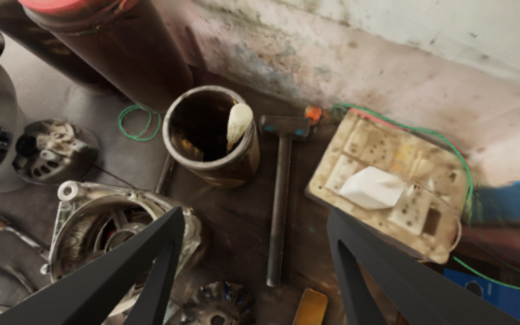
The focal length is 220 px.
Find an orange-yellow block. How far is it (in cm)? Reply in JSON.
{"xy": [314, 305], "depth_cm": 33.0}
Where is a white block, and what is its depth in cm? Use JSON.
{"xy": [374, 180], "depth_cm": 25.9}
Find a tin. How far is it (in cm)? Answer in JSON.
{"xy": [148, 50], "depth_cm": 31.2}
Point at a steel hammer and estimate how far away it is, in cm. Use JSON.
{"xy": [288, 129], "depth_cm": 38.1}
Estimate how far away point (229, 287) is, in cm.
32.4
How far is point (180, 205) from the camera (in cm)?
20.3
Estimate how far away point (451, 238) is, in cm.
30.2
